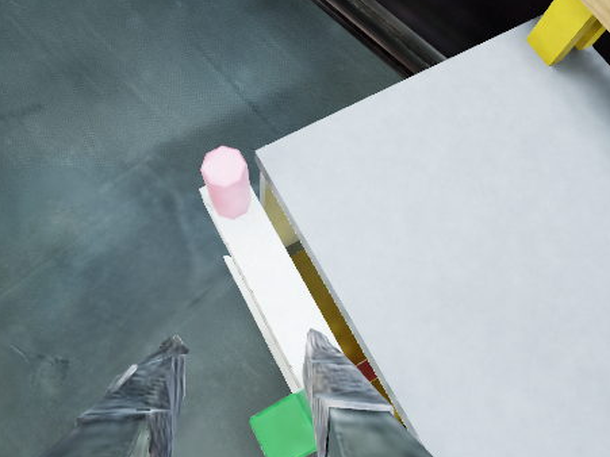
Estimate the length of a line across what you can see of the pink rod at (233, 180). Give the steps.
True size ≈ 1.2 cm
Endpoints: (207, 189), (248, 176)
Size in the image = √((248 − 207)² + (189 − 176)²) = 43 px
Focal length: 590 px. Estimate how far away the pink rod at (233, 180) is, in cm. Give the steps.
Depth = focal length × true size ÷ size in the image = 590 × 1.2 ÷ 43 = 16.5 cm
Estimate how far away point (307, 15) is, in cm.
40.4
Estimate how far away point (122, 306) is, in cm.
32.0
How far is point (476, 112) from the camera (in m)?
0.20
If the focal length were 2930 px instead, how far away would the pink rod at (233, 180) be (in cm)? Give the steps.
Depth = focal length × true size ÷ size in the image = 2930 × 1.2 ÷ 43 = 81.8 cm
